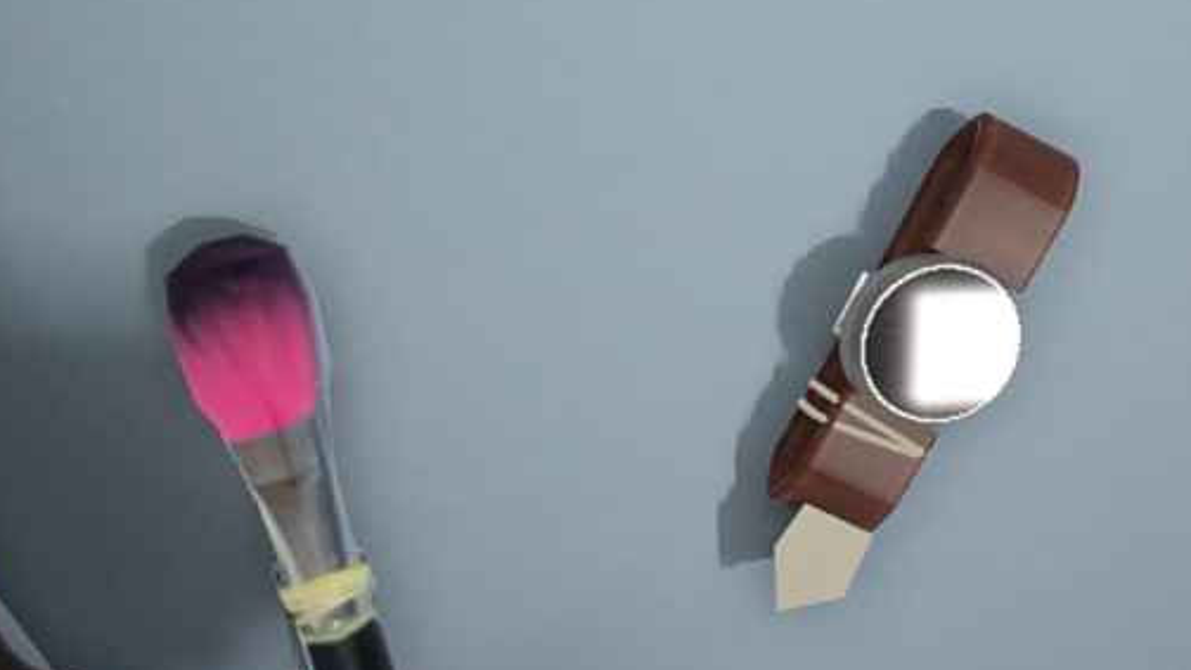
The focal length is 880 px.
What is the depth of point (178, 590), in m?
0.163
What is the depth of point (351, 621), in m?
0.149
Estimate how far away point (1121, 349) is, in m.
0.156
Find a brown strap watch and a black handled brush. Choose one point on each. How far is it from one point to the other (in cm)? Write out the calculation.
Brown strap watch: at (858, 439), depth ≈ 14.4 cm
Black handled brush: at (273, 375), depth ≈ 13.4 cm
Gap across the image ≈ 9.4 cm
Depth gap = 14.4 - 13.4 = 1.0 cm
Distance = sqrt(gap across the image^2 + depth gap^2) = sqrt(9.4^2 + 1.0^2) = 9.5 cm
